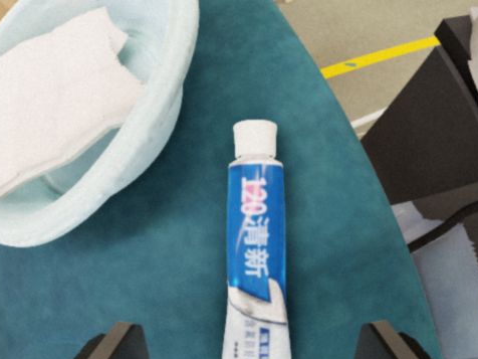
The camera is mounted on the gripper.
<question>Compute the left/right, up/down and forward/back components of the move to the white towel at (50,114), in the hand frame. A rough figure will do.</question>
<answer>15 centimeters to the left; 9 centimeters up; 11 centimeters forward</answer>
<question>To get my fingers lined up with the surface at (71,88), which way and how far do I move sideways? A rough figure will do.</question>
<answer>15 centimeters to the left</answer>
<question>Can you confirm the surface at (270,258) lies to the right of the end effector?</question>
<answer>yes</answer>
<question>Tell me the along-axis distance from the gripper's tips to the surface at (71,88). A rough figure will do.</question>
<answer>13 centimeters</answer>
<question>how far from the toothpaste tube at (253,341) are the gripper tips right now
A rough figure will do.</question>
<answer>10 centimeters</answer>
<question>Looking through the gripper camera, what's the vertical distance between the gripper's aim line and the surface at (71,88)? A rough figure will do.</question>
<answer>11 centimeters up</answer>
<question>How much approach distance remains between the fingertips and the surface at (270,258)? A rough figure will do.</question>
<answer>9 centimeters</answer>
